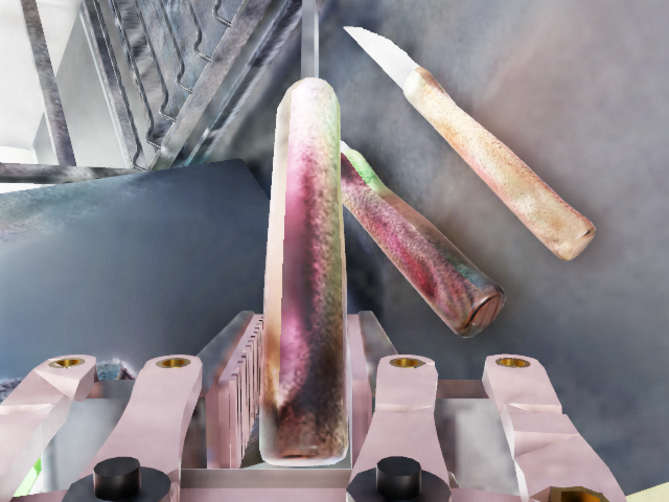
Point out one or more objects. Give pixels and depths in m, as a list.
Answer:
- small knife (306, 174): 0.177 m

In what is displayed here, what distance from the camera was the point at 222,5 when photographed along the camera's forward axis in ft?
1.382

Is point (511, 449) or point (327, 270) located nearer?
point (511, 449)

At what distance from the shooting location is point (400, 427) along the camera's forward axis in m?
0.084

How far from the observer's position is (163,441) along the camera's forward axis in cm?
8.0

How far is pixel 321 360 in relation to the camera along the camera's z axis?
0.156 m

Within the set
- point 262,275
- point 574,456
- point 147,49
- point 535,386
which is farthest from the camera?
point 147,49

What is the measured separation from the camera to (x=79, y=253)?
0.952 ft

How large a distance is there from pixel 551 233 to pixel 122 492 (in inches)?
7.83

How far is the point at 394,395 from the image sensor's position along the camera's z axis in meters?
0.096

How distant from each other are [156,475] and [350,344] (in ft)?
0.263

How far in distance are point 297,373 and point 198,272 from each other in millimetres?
172

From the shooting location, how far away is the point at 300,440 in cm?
14.7

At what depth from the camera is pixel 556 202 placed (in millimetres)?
235

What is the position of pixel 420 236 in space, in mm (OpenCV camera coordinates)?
(37, -6, 274)

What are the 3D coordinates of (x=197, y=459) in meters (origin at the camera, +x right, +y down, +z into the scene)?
(-0.023, 0.035, 0.109)

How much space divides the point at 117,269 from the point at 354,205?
0.112m

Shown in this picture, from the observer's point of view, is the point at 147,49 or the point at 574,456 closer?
the point at 574,456
